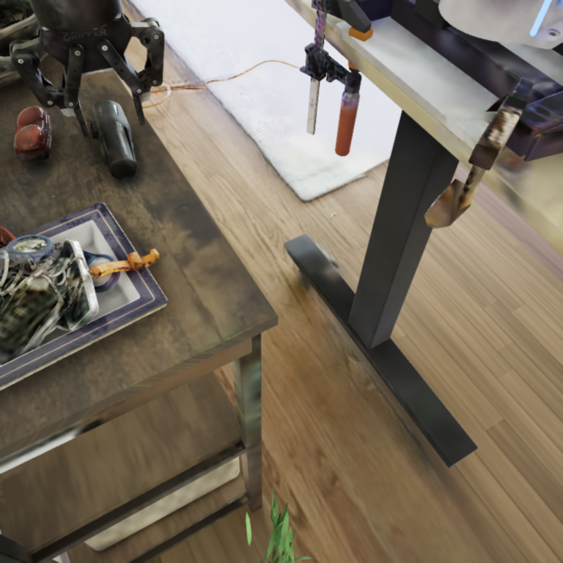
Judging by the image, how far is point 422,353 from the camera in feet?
4.259

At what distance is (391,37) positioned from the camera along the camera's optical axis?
0.727 metres

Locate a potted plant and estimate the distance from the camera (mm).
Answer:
(282, 531), 617 mm

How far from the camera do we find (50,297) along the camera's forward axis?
409 mm

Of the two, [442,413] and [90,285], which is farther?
[442,413]

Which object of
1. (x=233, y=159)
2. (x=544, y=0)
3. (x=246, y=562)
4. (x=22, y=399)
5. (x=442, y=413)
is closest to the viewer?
(x=22, y=399)

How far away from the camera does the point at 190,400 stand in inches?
30.09

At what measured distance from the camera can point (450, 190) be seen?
0.594 meters

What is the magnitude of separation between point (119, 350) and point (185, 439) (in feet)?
1.104

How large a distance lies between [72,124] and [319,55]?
0.383 metres

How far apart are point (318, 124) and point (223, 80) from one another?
16.60 inches

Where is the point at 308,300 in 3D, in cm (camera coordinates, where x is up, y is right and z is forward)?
(-5.0, 7.3, 138.4)

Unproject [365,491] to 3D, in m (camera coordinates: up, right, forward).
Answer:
(-0.446, 0.178, 1.099)

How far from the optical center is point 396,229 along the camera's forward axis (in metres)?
0.881

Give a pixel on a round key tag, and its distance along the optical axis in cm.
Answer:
[33,246], 42.8 cm

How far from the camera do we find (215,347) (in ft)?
1.450

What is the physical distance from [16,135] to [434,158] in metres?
0.527

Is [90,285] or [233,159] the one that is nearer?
[90,285]

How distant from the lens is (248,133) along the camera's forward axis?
5.822 ft
